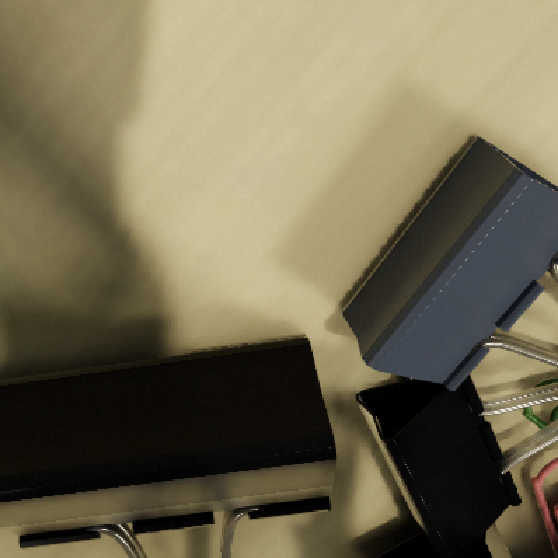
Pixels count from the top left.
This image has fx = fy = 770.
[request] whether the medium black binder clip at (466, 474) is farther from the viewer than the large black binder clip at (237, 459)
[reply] yes
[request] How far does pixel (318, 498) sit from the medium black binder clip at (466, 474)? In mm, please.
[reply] 23
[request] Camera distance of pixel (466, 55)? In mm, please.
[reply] 105
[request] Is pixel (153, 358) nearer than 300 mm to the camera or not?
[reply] yes
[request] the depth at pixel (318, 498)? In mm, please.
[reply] 127
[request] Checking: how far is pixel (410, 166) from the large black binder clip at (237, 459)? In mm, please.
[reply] 47
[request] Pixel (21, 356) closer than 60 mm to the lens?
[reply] no
